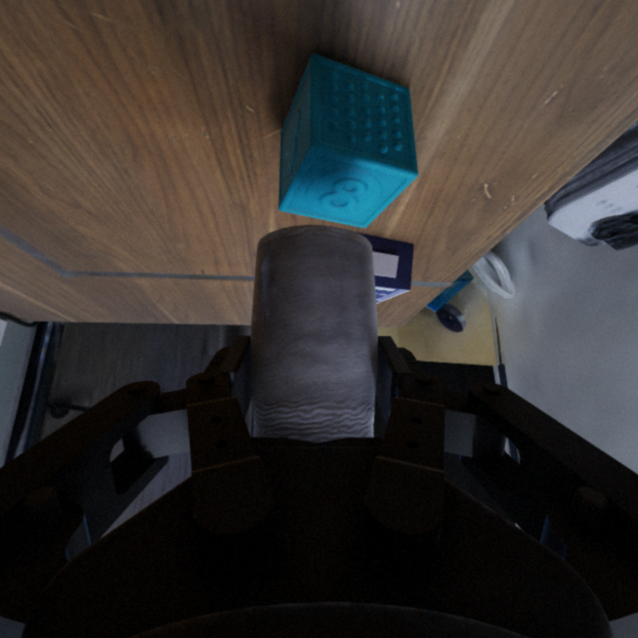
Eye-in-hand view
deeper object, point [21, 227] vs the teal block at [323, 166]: point [21, 227]
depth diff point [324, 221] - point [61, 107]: 0.117 meters
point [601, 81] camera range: 0.188 meters
